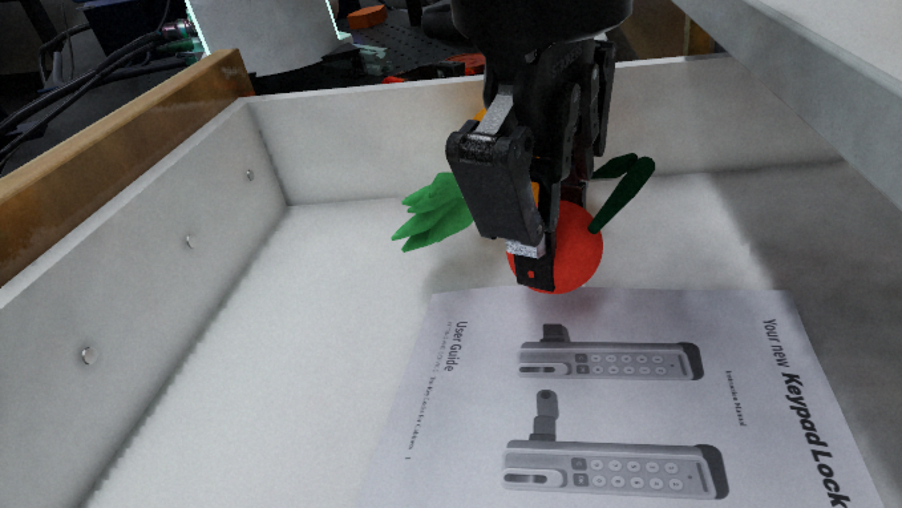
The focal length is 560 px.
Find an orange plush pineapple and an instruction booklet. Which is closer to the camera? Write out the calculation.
Orange plush pineapple: pixel (431, 212), depth ≈ 34.0 cm
Instruction booklet: pixel (660, 459), depth ≈ 24.5 cm
Depths: 24.5 < 34.0
Closer: instruction booklet
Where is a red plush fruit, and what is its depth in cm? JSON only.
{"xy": [574, 224], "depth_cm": 28.5}
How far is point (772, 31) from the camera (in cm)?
23.2
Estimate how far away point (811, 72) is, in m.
0.20
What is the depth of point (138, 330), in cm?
30.6
